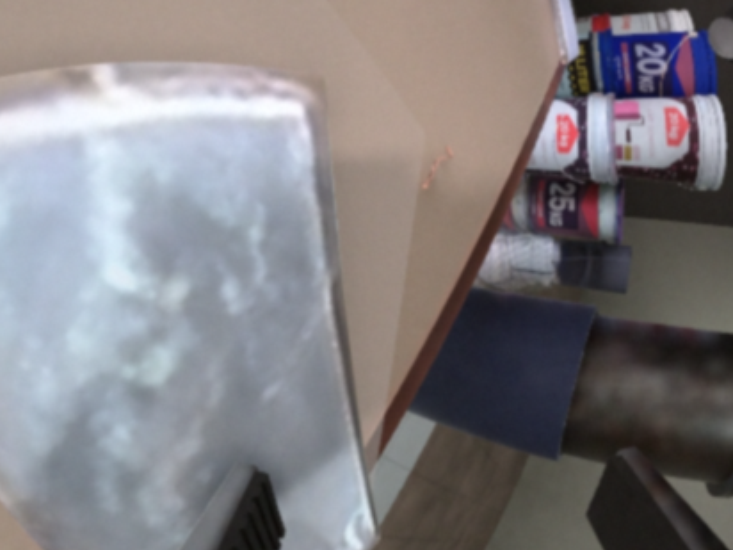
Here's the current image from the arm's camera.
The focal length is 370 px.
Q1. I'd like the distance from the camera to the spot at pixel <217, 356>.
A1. Around 65 millimeters

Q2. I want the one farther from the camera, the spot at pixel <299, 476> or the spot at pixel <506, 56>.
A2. The spot at pixel <506, 56>

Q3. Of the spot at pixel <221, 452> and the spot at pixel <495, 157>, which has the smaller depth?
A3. The spot at pixel <221, 452>

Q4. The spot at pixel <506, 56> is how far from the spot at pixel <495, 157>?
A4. Around 61 millimeters

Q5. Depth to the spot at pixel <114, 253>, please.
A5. Around 48 millimeters

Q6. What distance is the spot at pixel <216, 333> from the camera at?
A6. Around 65 millimeters

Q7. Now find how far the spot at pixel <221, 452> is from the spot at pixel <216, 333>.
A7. Around 26 millimeters

